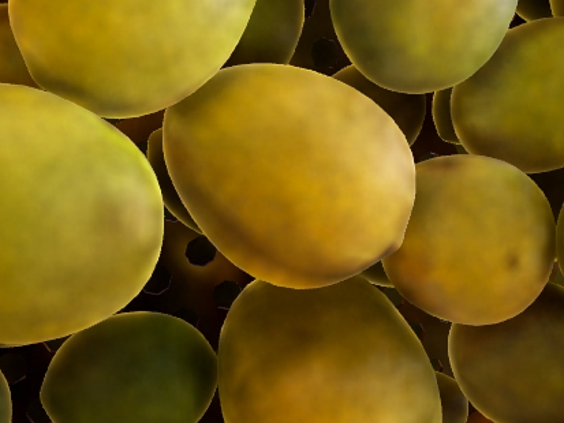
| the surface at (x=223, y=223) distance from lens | 0.136m |
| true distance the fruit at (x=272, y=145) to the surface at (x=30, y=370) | 0.132m |
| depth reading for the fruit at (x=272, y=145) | 0.126m |
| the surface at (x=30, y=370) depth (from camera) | 0.202m |
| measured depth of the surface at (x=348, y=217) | 0.131m |
